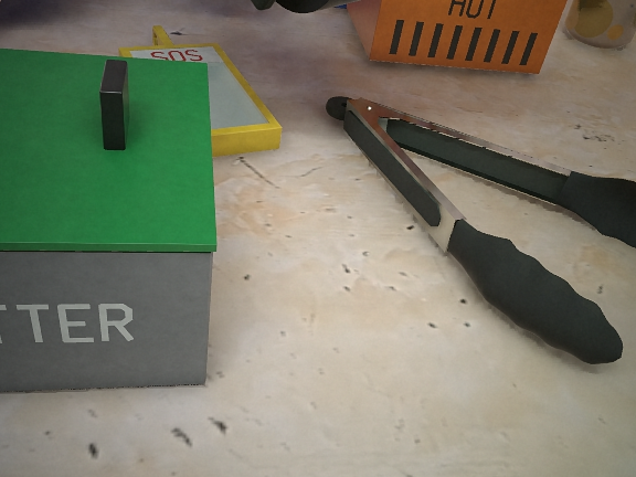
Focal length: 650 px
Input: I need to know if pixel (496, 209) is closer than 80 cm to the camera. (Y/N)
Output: Y
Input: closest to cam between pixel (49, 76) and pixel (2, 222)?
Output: pixel (2, 222)
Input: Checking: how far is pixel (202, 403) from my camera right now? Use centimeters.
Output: 25.5 cm
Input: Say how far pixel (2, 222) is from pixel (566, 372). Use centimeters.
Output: 23.9 cm
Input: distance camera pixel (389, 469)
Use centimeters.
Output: 24.4 cm
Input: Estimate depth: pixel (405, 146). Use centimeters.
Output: 42.5 cm
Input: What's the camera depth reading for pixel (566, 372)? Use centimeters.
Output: 29.5 cm
